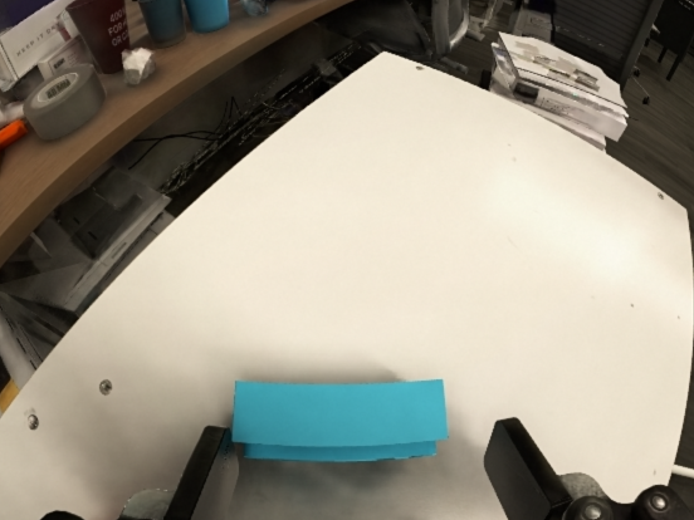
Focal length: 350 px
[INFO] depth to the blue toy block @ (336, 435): 9 cm
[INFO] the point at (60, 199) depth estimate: 30 cm
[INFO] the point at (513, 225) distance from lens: 17 cm
